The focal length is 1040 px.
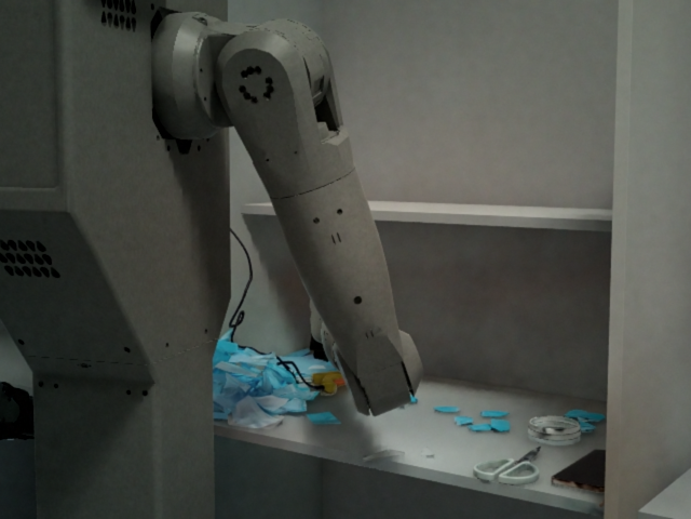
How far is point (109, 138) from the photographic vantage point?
1153 mm

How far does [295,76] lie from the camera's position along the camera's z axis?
3.940 feet

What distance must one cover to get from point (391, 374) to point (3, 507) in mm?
1751

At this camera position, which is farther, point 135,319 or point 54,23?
point 135,319

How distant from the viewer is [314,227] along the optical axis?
1261mm

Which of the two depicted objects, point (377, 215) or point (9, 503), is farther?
point (9, 503)

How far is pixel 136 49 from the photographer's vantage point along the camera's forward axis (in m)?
1.20

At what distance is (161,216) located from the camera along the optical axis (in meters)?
1.27

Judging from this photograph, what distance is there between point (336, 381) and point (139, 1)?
1.00 m

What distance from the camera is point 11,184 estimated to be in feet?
3.66

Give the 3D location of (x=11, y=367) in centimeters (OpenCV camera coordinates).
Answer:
(-71.6, 23.0, 223.9)

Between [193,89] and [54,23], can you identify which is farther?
[193,89]

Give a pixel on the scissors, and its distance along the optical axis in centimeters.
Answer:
(506, 465), 151.5 centimeters

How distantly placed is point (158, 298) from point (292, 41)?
0.35 meters

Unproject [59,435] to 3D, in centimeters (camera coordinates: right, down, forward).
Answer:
(-36.3, 22.3, 132.7)

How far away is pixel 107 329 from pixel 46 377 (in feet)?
0.53

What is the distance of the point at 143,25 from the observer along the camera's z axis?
121.1cm

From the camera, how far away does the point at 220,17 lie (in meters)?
1.40
